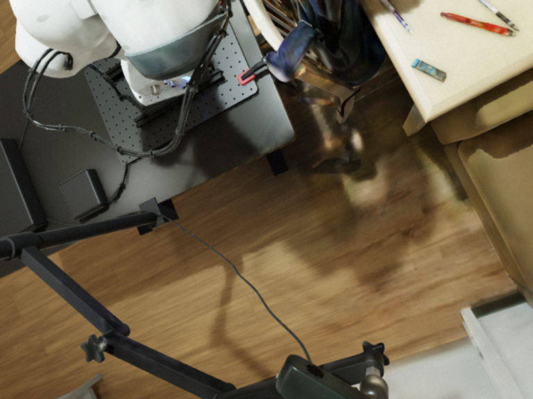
Query: Hey, how wide's the dark grey box located at (83, 199)? Tell me briefly.
Result: Something like 12.3 centimetres.
Query: depth of the backpack
Tell me briefly.
Result: I'd estimate 80.4 centimetres.
